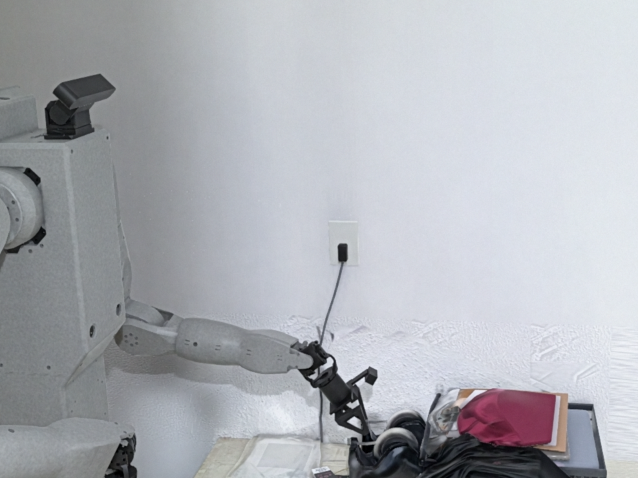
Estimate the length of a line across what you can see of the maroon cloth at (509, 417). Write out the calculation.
Actual size ≈ 21.3 cm
Endpoints: (460, 412), (553, 422)
Apparent size = sqrt((553 - 460)^2 + (422 - 412)^2) = 94 px
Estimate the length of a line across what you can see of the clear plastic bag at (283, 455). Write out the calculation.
Actual size ≈ 11.9 cm
Endpoints: (263, 454), (308, 458)
Apparent size = sqrt((308 - 263)^2 + (458 - 454)^2) = 45 px
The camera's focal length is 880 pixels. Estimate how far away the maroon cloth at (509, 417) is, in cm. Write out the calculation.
Distance from the camera = focal length * actual size / apparent size = 880 * 21.3 / 94 = 199.4 cm
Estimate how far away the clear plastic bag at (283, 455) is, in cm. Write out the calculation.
Distance from the camera = focal length * actual size / apparent size = 880 * 11.9 / 45 = 232.7 cm
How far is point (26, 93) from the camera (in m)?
1.833
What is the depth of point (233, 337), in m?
2.082
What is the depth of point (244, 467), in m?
2.231
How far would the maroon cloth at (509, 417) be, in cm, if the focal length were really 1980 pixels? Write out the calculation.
Distance from the camera = focal length * actual size / apparent size = 1980 * 21.3 / 94 = 448.7 cm
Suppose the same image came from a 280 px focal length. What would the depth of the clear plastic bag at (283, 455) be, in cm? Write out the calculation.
Distance from the camera = focal length * actual size / apparent size = 280 * 11.9 / 45 = 74.0 cm
